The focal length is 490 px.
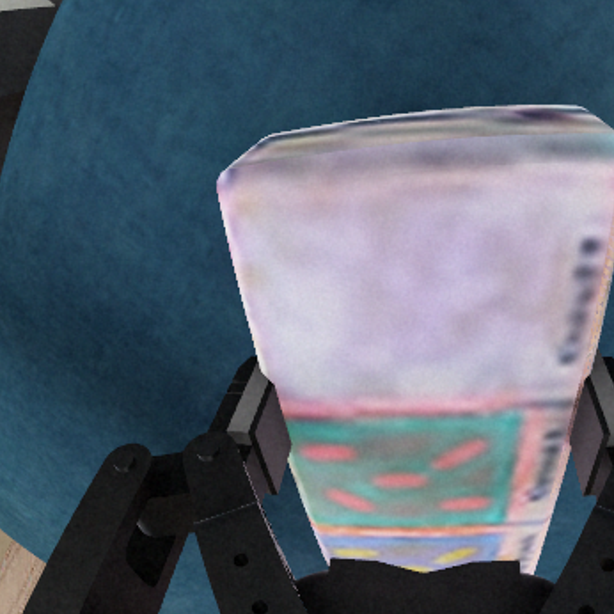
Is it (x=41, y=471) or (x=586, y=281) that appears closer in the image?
(x=586, y=281)

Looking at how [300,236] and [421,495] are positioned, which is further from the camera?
[421,495]

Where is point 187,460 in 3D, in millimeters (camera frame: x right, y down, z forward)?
(-26, 31, 96)

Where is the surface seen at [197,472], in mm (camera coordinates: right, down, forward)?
(-23, 32, 93)

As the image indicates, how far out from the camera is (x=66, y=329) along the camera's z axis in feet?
0.931

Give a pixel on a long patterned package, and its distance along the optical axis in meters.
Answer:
(465, 267), 0.087 meters

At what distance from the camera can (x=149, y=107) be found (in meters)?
0.195

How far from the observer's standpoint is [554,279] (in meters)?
0.083

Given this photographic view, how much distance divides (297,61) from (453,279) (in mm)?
124

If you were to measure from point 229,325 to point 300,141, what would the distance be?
15.8 centimetres

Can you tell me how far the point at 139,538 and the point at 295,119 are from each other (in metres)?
0.153

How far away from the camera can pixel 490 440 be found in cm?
11.1

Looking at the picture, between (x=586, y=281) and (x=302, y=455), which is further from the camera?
(x=302, y=455)

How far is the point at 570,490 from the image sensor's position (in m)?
0.257

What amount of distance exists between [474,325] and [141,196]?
17.8 centimetres

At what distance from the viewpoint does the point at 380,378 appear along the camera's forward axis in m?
0.107

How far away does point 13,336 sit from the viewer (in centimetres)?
30.7

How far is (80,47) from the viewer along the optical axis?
188mm
